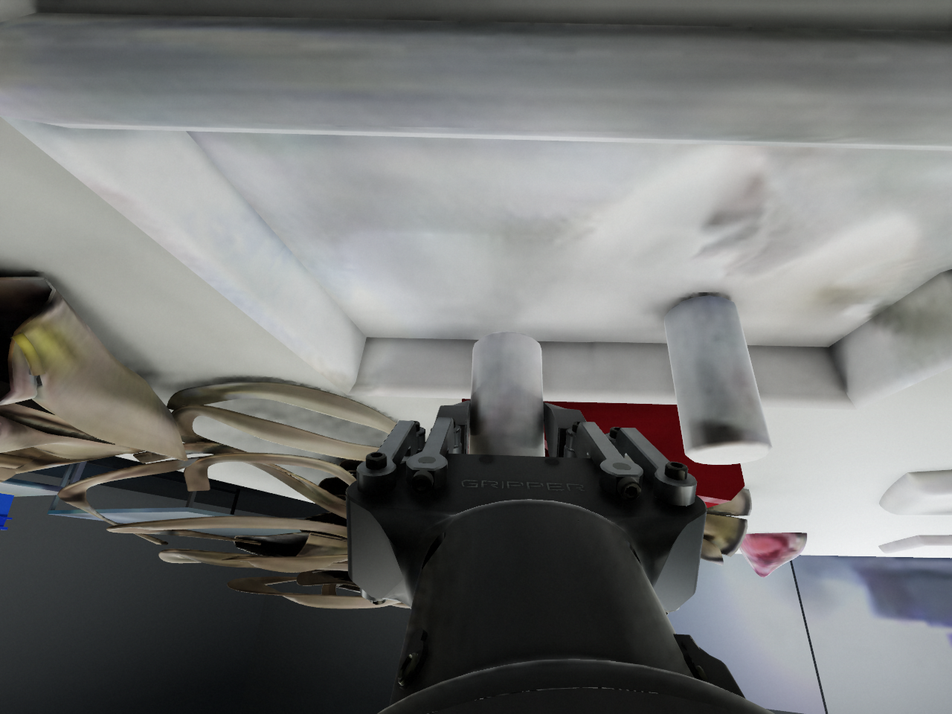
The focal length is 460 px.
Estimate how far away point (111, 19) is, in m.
0.125
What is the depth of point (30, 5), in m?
0.128
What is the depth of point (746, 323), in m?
0.256
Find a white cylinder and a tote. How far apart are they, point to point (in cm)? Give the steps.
White cylinder: pixel (718, 427), depth ≈ 20.2 cm
Tote: pixel (47, 344), depth ≈ 24.9 cm
Gap in the image plane ≈ 34.1 cm
Depth gap = 24.9 - 20.2 = 4.7 cm
Distance = √(gap in the image plane² + depth gap²) = √(34.1² + 4.7²) = 34.4 cm
